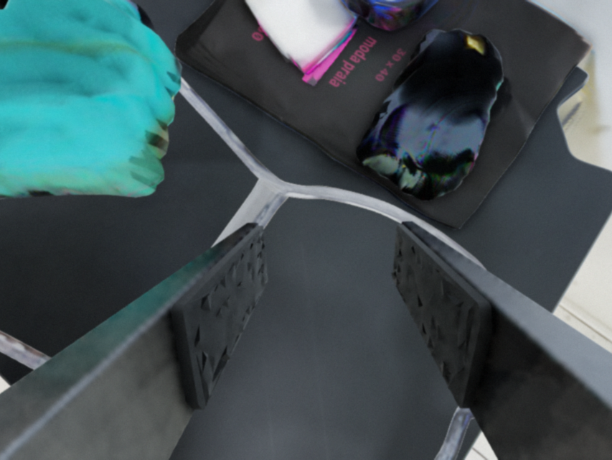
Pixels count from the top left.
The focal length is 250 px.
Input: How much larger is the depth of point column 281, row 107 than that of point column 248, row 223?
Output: 208 mm
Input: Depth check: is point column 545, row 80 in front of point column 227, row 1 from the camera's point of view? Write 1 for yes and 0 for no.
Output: 1
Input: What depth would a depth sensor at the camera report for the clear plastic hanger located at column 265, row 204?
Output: 282 mm
